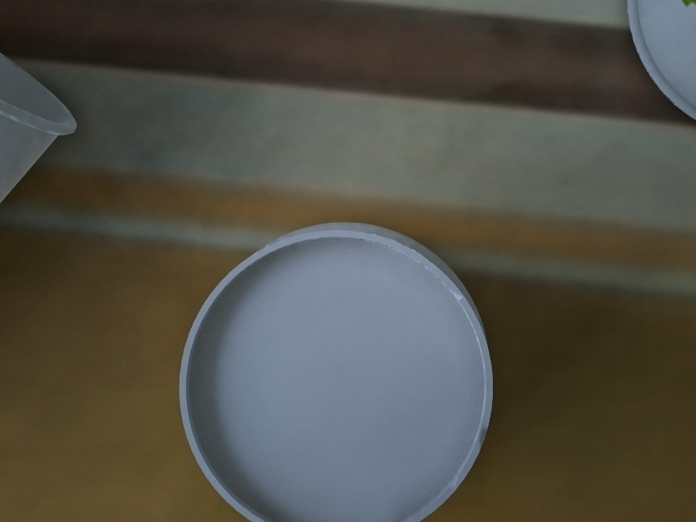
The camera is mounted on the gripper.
Query: Give me the range from the camera to the spot at (241, 333). [cm] Tell me briefly.
Result: 15.7cm or so.
Query: Range to the spot at (298, 285)? [cm] Tell me briefly.
Result: That's 15.8cm.
Query: If I'm looking through this camera, how far away is the spot at (261, 470)? [cm] Tell me briefly.
Result: It's 15.5cm away.
